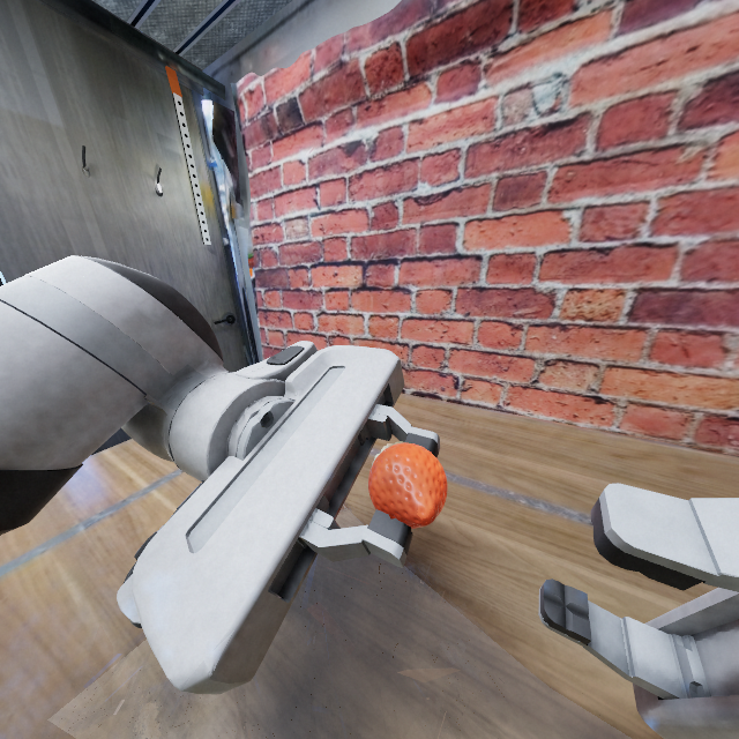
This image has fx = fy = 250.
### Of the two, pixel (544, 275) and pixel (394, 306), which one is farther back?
pixel (394, 306)

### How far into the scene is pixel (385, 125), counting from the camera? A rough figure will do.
0.59 m

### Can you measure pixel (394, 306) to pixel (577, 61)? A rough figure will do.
0.51 m

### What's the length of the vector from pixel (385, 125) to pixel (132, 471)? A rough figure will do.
0.90 m

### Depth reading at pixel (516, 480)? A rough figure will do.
0.40 m

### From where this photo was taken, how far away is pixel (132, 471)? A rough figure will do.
0.46 m

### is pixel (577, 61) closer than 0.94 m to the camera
yes

